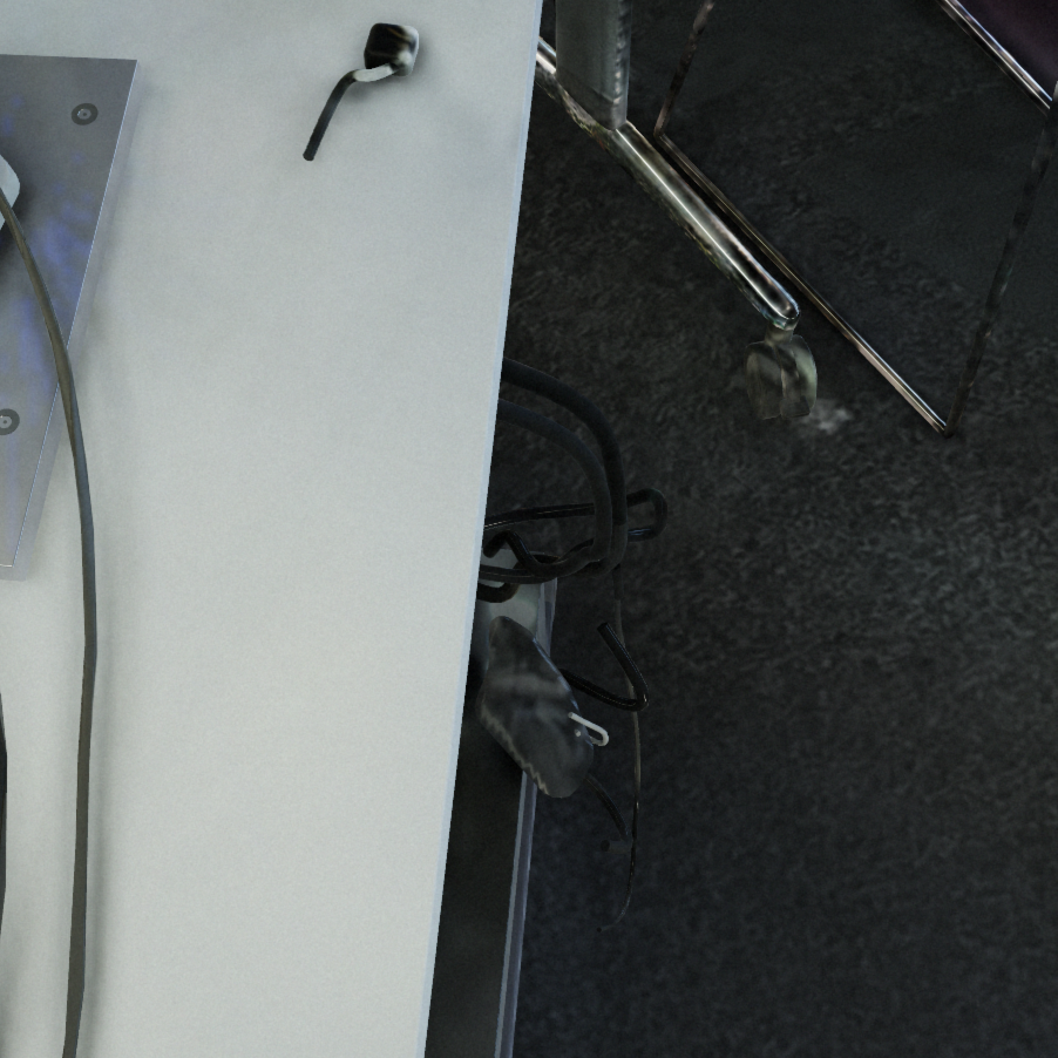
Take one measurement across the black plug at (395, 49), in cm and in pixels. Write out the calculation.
Actual size ~ 2.2 cm
Endpoints: (367, 41), (416, 55)
Size in the image = sqrt((416 - 367)**2 + (55 - 41)**2) = 51 px
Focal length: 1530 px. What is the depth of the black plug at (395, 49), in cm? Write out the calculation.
Depth = focal length * actual size / size in the image = 1530 * 2.2 / 51 = 66.0 cm
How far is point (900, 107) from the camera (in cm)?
158.4
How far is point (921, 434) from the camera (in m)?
1.44
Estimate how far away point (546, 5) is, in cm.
166.8
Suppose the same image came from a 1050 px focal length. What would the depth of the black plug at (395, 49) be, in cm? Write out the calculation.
Depth = focal length * actual size / size in the image = 1050 * 2.2 / 51 = 45.3 cm
